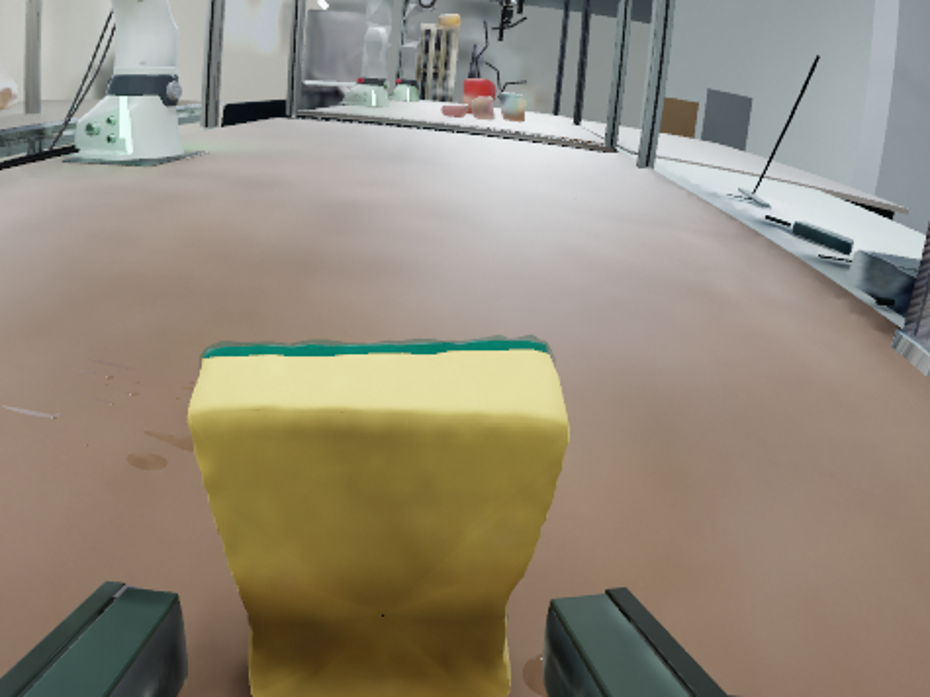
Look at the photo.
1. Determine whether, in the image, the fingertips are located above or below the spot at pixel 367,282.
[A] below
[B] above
[A]
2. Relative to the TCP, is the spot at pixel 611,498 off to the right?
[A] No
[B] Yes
[B]
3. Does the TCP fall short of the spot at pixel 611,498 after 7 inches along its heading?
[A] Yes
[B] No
[B]
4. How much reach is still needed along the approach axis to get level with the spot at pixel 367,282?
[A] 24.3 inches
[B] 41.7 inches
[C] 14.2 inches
[C]
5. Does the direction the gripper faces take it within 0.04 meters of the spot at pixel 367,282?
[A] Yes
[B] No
[B]
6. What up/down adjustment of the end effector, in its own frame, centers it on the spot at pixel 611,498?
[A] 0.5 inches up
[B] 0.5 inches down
[B]
